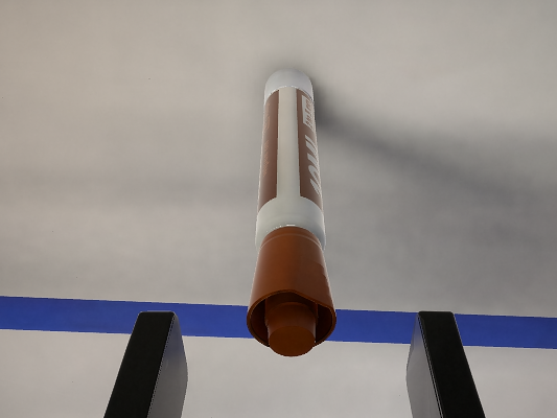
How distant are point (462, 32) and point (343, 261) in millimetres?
114

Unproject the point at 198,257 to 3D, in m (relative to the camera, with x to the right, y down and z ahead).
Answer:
(-0.037, 0.022, 0.258)

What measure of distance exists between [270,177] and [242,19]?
0.245 ft

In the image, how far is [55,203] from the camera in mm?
240

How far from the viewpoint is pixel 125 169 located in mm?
230

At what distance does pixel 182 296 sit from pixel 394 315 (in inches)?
4.19

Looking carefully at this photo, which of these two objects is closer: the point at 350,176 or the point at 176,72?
the point at 176,72

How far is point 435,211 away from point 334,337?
0.297ft

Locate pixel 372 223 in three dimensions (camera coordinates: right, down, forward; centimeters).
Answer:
(4.2, 0.6, 24.5)

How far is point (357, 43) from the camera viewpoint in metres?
0.20

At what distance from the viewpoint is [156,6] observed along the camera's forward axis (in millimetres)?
191

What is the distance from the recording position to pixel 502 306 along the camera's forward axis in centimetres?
27.5

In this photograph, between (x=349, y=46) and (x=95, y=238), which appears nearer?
(x=349, y=46)

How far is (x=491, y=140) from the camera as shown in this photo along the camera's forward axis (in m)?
0.22

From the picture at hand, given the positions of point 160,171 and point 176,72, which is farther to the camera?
point 160,171

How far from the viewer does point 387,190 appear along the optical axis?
235mm

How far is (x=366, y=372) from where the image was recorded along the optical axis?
1.005 ft
